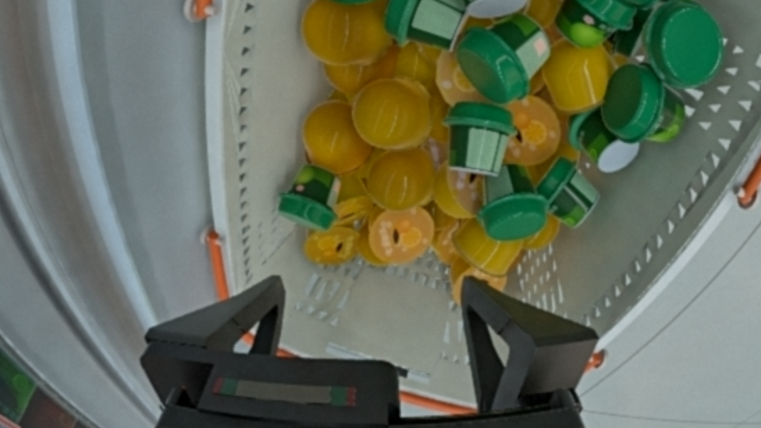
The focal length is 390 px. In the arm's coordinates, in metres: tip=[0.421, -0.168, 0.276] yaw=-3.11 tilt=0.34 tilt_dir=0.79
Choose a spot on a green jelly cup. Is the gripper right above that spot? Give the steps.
Green jelly cup: pixel (483, 132)
Where the gripper would land: (429, 115)
Gap right in the image ~ 0.044 m
Gap up in the image ~ 0.013 m (measured in the arm's xy plane; from this camera angle, the point appears below the landing spot)
Image right, in the arm's axes = (cos(yaw), sin(yaw)) = (cos(-3.11), sin(-3.11)) = (-1.000, -0.032)
Image up, in the arm's axes = (-sin(yaw), cos(yaw)) = (0.032, -1.000)
Move = gap right * image right + gap up * image up = 0.044 * (-1.000, -0.032) + 0.013 * (0.032, -1.000) = (-0.044, -0.014) m
New position = tip + move = (0.421, -0.168) + (-0.044, -0.014) = (0.377, -0.182) m
Distance to move = sqrt((-0.044)**2 + (-0.014)**2) = 0.046 m
Lined up (within 0.02 m)? 0.046 >= 0.02, so no
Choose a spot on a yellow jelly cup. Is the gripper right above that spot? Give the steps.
Yellow jelly cup: pixel (391, 191)
Where the gripper would land: (429, 115)
Gap right in the image ~ -0.024 m
Gap up in the image ~ -0.060 m
Image right, in the arm's axes = (cos(yaw), sin(yaw)) = (cos(-3.11), sin(-3.11)) = (-1.000, -0.032)
Image up, in the arm's axes = (-sin(yaw), cos(yaw)) = (0.032, -1.000)
Move = gap right * image right + gap up * image up = -0.024 * (-1.000, -0.032) + (-0.060) * (0.032, -1.000) = (0.022, 0.061) m
New position = tip + move = (0.421, -0.168) + (0.022, 0.061) = (0.443, -0.107) m
Distance to move = sqrt(0.022**2 + 0.061**2) = 0.065 m
Lined up (within 0.02 m)? 0.065 >= 0.02, so no
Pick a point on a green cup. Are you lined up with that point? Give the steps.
Green cup: pixel (686, 52)
Where the gripper would land: (429, 115)
Gap right in the image ~ 0.165 m
Gap up in the image ~ 0.104 m
Image right, in the arm's axes = (cos(yaw), sin(yaw)) = (cos(-3.11), sin(-3.11)) = (-1.000, -0.032)
Image up, in the arm's axes = (-sin(yaw), cos(yaw)) = (0.032, -1.000)
Move = gap right * image right + gap up * image up = 0.165 * (-1.000, -0.032) + 0.104 * (0.032, -1.000) = (-0.162, -0.109) m
New position = tip + move = (0.421, -0.168) + (-0.162, -0.109) = (0.259, -0.277) m
Distance to move = sqrt((-0.162)**2 + (-0.109)**2) = 0.195 m
Lined up (within 0.02 m)? 0.195 >= 0.02, so no
